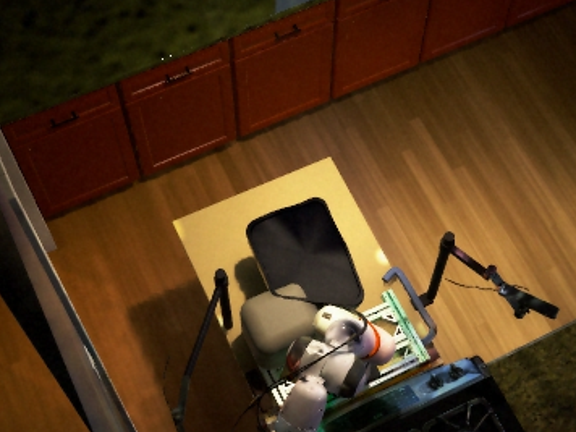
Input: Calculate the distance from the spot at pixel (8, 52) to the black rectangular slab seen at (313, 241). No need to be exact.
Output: ~1.4 m.
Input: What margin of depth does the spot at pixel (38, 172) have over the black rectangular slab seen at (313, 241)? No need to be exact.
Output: ~0.8 m.
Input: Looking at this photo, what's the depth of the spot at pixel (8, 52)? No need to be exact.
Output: ~3.9 m.
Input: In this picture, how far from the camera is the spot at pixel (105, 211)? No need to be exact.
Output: ~4.7 m.
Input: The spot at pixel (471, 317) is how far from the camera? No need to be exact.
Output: ~4.4 m.
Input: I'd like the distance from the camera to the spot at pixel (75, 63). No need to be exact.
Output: ~3.9 m.
